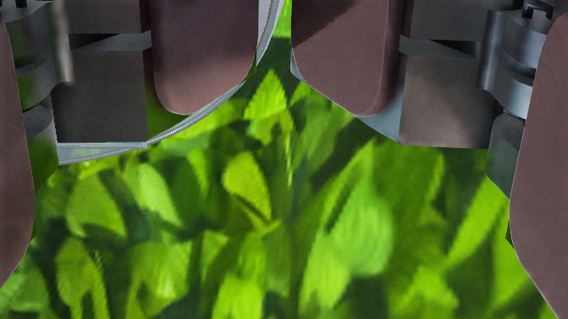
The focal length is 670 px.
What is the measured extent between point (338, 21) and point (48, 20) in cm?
4.6

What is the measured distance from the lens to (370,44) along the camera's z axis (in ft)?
0.347

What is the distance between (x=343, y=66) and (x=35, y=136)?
5.1cm

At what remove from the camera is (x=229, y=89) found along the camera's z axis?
0.123 meters

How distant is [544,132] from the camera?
0.231ft

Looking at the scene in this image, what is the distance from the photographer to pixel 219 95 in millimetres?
120

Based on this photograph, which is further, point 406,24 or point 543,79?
point 406,24

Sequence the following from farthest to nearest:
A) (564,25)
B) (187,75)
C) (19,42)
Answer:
(187,75), (19,42), (564,25)

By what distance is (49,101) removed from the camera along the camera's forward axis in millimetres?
103

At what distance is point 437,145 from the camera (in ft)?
0.356

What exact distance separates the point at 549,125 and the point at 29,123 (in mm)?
70

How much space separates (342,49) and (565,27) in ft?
0.168

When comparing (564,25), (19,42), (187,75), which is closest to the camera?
(564,25)

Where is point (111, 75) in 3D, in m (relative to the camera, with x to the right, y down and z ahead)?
(-0.026, -0.013, 0.102)

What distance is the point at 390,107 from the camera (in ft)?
0.356

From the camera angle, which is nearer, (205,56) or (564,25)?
(564,25)

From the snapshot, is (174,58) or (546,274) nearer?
(546,274)

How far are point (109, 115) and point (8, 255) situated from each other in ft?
0.122

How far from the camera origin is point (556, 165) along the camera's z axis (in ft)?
0.223

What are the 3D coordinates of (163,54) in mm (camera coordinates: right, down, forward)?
(-18, -16, 102)

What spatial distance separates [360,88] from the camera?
11.1 cm

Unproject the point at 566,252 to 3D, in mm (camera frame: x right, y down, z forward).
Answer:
(28, 9, 67)
